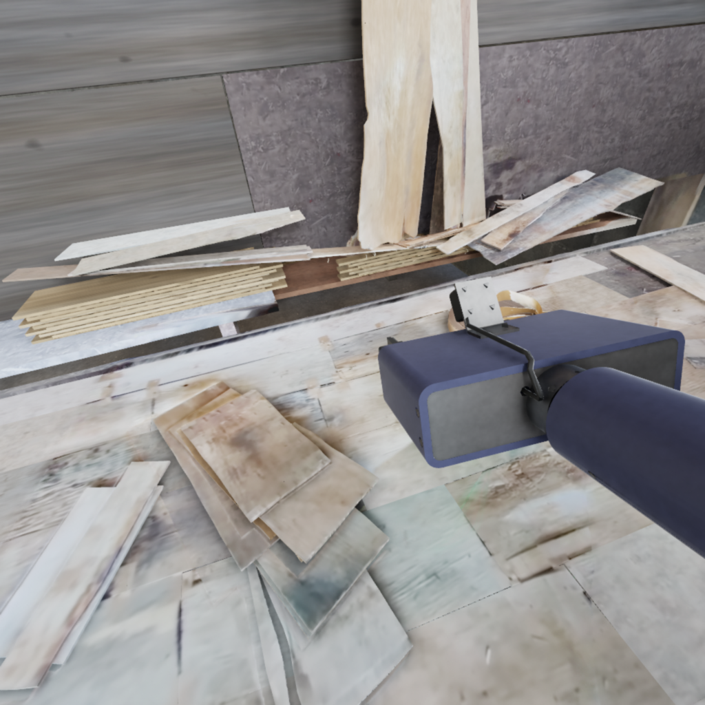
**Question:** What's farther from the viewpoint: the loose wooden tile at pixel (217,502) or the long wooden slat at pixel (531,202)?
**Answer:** the long wooden slat

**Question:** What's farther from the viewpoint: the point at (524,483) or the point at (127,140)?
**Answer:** the point at (127,140)

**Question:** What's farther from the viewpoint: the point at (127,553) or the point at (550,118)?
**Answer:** the point at (550,118)

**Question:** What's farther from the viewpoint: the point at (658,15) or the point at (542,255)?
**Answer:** the point at (542,255)

